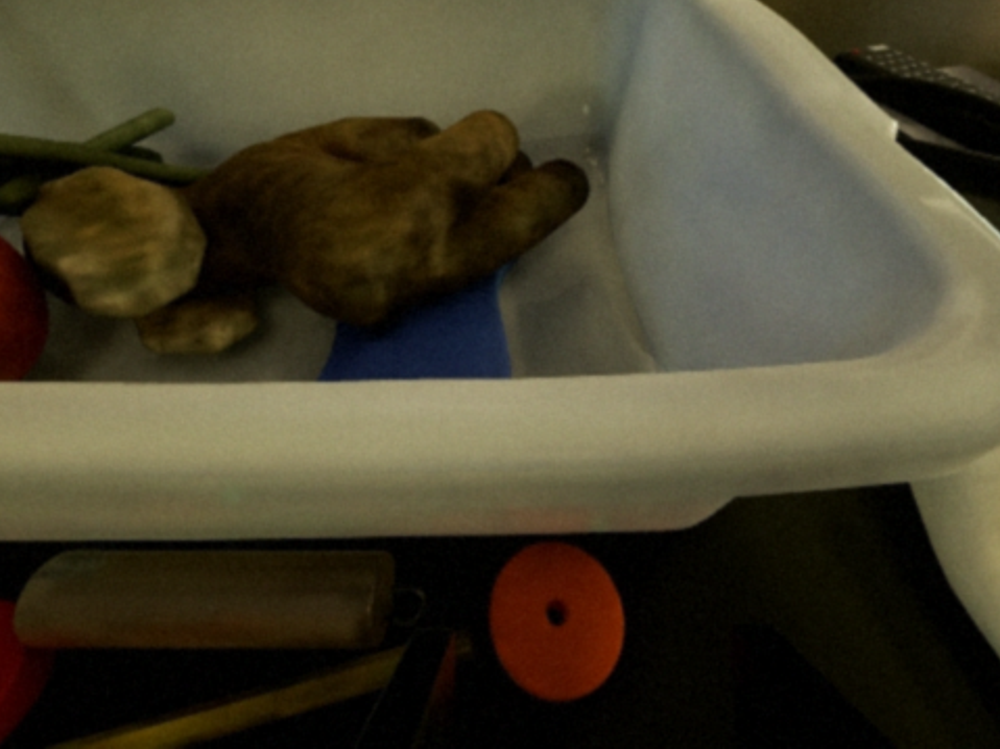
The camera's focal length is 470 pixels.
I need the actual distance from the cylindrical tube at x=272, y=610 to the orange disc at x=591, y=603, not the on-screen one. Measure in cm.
~8 centimetres

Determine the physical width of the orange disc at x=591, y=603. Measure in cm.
~3 centimetres

